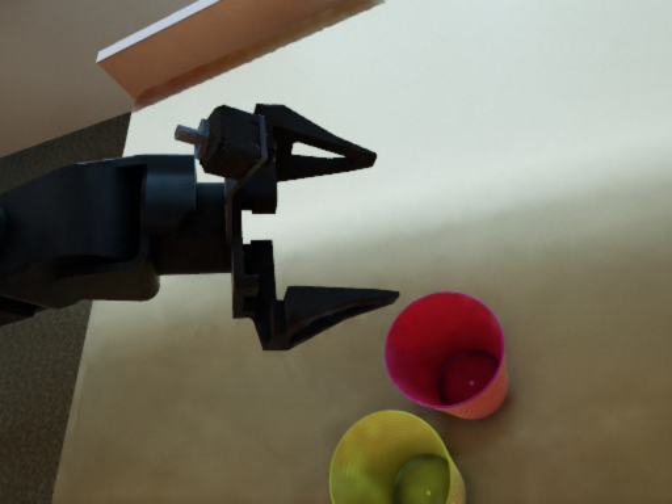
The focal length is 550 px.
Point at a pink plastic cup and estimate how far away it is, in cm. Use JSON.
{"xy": [462, 351], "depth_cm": 42.5}
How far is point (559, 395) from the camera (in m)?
0.382
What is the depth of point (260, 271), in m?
0.355
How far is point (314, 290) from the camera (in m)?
0.309
